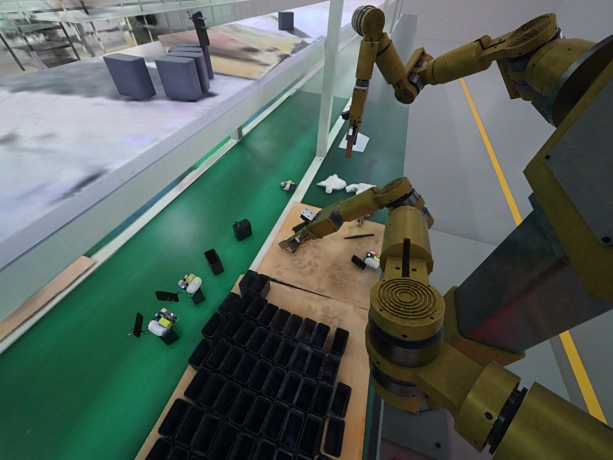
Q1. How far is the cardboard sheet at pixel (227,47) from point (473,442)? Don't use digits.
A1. eight hundred eighty-two millimetres

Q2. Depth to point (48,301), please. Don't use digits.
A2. six hundred thirteen millimetres

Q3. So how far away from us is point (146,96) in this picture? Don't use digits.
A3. three hundred ninety-three millimetres

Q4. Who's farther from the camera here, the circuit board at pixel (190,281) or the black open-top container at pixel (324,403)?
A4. the circuit board

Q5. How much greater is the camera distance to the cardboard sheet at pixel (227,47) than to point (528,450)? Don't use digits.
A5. four hundred eighty-seven millimetres

